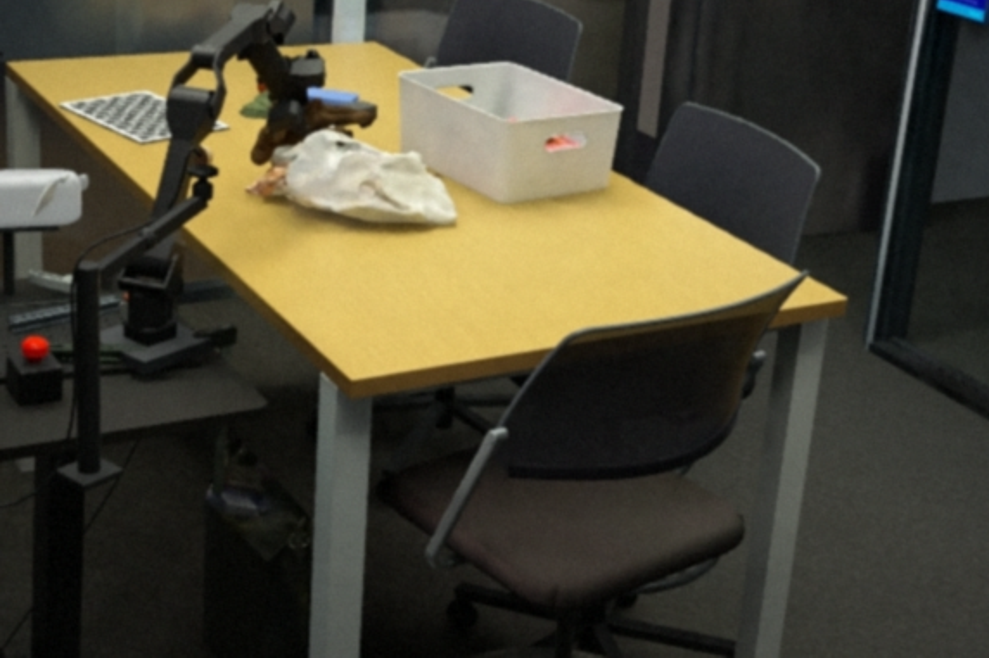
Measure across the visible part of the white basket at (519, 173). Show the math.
Physical size ≈ 44.5 cm
Opposite edges: (399, 136), (616, 131)
Apparent size = √((616 - 399)² + (136 - 131)²) = 217 px
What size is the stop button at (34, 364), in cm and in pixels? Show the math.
Physical size ≈ 10.1 cm
Opposite edges: (34, 336), (34, 404)
Apparent size = 404 - 336 = 68 px
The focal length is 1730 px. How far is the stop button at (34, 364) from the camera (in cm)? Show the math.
Distance = focal length × physical size / apparent size = 1730 × 10.1 / 68 = 257.0 cm
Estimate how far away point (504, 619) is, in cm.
375.5
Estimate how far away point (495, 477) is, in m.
2.694
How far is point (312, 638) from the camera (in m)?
2.685
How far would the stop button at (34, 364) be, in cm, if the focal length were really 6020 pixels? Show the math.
Distance = focal length × physical size / apparent size = 6020 × 10.1 / 68 = 894.1 cm
